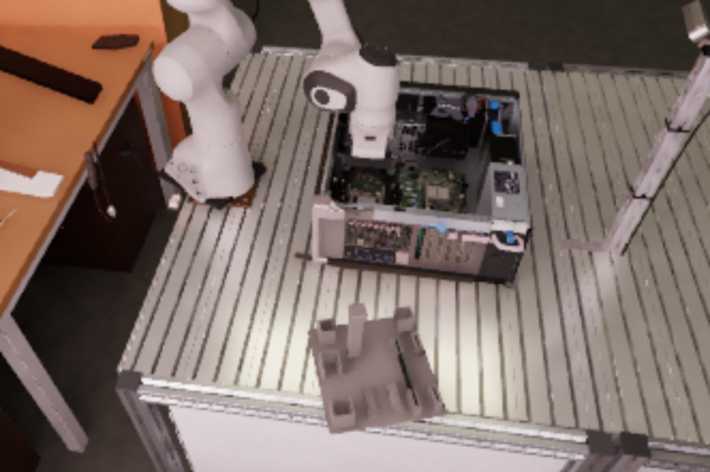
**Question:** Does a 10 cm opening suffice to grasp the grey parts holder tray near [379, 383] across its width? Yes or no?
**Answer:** no

